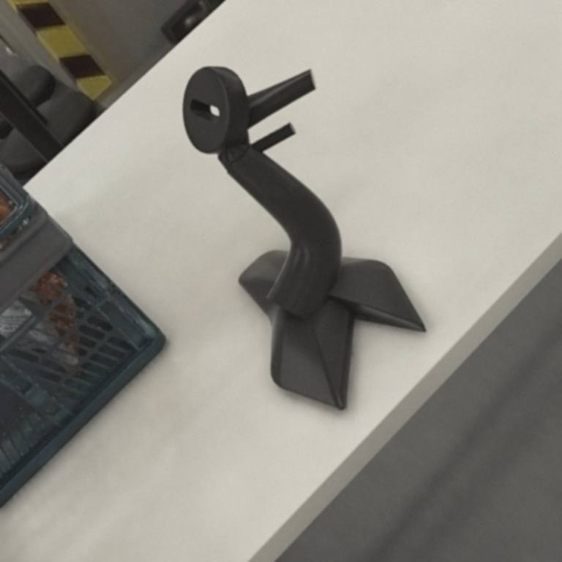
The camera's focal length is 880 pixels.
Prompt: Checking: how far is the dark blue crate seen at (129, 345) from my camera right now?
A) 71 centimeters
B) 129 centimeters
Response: A)

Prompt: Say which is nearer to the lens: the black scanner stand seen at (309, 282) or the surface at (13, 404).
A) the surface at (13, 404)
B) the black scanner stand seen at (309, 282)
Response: B)

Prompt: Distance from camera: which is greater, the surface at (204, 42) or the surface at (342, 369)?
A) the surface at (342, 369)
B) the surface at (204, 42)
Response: B)

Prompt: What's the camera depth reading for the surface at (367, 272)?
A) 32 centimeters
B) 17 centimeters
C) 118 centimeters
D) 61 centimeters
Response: D)

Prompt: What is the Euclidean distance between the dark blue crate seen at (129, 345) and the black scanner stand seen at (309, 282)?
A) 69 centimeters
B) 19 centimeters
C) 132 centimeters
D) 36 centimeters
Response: B)

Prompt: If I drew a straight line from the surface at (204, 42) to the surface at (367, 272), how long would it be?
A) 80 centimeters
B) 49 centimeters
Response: B)

